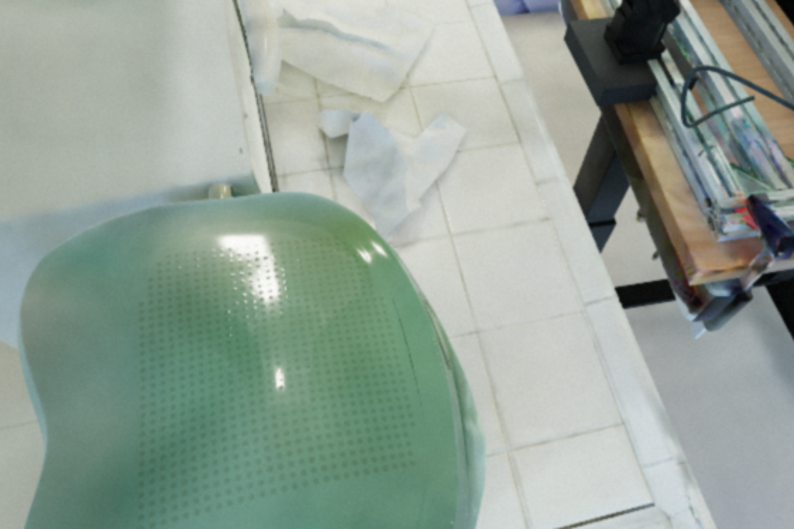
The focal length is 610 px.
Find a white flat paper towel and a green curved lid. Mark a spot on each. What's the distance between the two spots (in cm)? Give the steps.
White flat paper towel: at (344, 55), depth ~ 75.6 cm
Green curved lid: at (270, 491), depth ~ 27.1 cm
Offset in the image plane ~ 32.4 cm
Depth offset = 75.6 - 27.1 = 48.5 cm
Straight-line distance = sqrt(offset in the image plane**2 + depth offset**2) = sqrt(32.4**2 + 48.5**2) = 58.3 cm
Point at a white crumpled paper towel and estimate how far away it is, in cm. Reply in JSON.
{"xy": [394, 172], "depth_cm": 65.4}
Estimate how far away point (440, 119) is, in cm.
70.9
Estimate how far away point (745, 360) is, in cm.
156.5
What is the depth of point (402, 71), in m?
0.757
